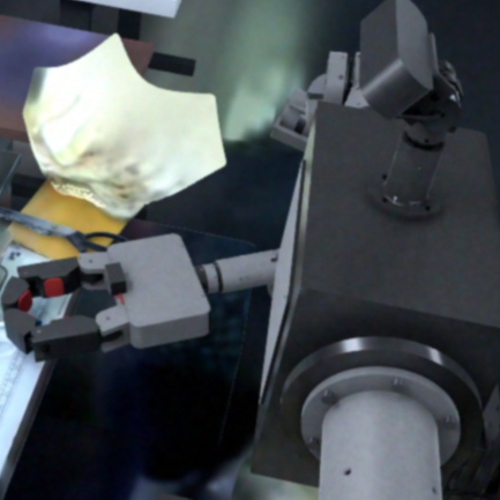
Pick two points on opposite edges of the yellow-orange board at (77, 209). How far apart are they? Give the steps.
Physical size ≈ 17.3 cm
Edge pixels: (31, 197), (129, 223)
Size in the image = √((129 - 31)² + (223 - 197)²) = 101 px
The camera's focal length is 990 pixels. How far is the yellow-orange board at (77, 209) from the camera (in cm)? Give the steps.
Depth = focal length × physical size / size in the image = 990 × 17.3 / 101 = 169.6 cm
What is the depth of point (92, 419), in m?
2.26
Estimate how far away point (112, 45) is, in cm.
205.9
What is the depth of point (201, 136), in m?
1.87
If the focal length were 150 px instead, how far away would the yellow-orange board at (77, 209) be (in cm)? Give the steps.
Depth = focal length × physical size / size in the image = 150 × 17.3 / 101 = 25.7 cm
